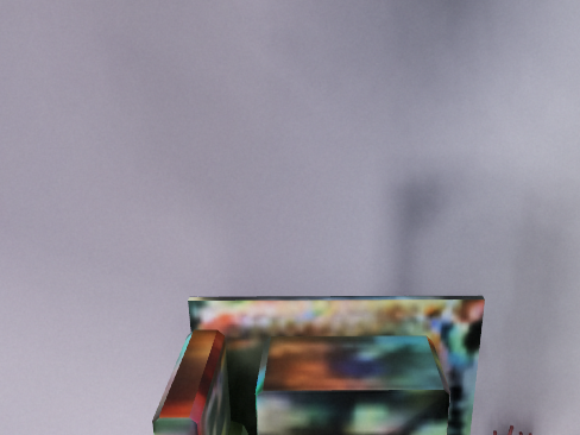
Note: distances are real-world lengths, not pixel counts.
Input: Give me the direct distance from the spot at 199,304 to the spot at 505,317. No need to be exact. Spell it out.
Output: ten centimetres
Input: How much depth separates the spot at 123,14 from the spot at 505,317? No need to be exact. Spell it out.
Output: two centimetres
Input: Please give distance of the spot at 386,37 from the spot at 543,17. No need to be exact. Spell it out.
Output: four centimetres
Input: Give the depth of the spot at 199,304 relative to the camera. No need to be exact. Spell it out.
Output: ten centimetres
